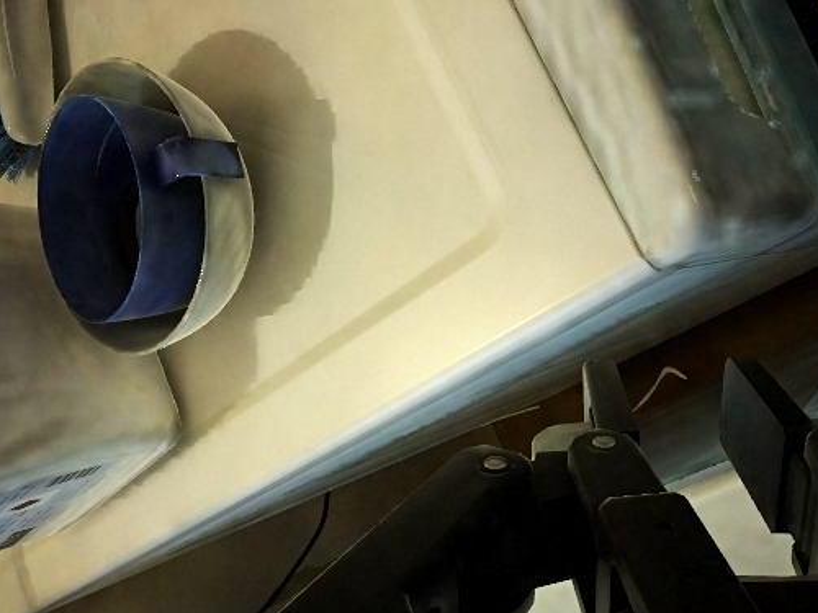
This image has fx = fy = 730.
Say whether I should move up or down, in my camera's view, to point at the spot at pixel (753, 210).

Up

Distance between end-effector fingertips and the spot at pixel (25, 326), in cm?

34.3cm

how much distance between gripper fingers and the spot at pixel (547, 90)
[cm]

15.4cm

The gripper needs to line up with the spot at pixel (753, 210); what side-to-side move does that take, in cm?

6.0cm right

